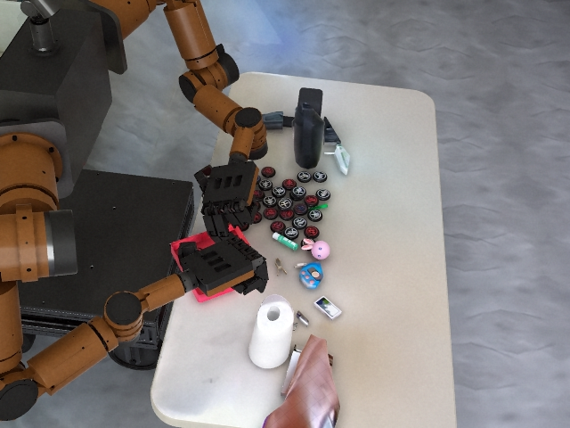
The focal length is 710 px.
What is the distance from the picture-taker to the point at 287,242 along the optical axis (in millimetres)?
1984

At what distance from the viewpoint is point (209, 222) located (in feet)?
5.846

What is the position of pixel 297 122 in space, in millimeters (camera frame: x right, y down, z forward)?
(36, -275, 2151)

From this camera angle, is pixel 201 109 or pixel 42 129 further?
pixel 201 109

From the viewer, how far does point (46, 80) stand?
1.522 m

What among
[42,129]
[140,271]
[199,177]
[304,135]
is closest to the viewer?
[42,129]

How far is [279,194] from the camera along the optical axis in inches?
83.47

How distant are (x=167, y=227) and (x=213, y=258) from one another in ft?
1.838

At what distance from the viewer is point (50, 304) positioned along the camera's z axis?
6.180 feet

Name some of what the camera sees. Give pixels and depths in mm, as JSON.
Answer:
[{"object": "blue gadget", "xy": [312, 275], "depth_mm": 1906}, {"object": "small printed box", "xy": [333, 310], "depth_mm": 1841}, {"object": "white diamond-shaped block", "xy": [345, 156], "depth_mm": 2244}, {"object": "white paper roll", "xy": [278, 312], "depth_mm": 1699}, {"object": "pinkish-brown pouch", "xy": [309, 392], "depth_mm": 1619}]

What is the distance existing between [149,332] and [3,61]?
0.787 m

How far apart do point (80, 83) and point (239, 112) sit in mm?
457

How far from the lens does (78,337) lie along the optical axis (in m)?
1.440

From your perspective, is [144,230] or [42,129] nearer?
[42,129]

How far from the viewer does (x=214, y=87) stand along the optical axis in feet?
6.709

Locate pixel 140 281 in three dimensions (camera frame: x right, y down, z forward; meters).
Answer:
(-0.397, 0.184, 1.954)

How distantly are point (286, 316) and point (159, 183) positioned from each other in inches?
29.62

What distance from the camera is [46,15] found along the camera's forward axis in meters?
1.452
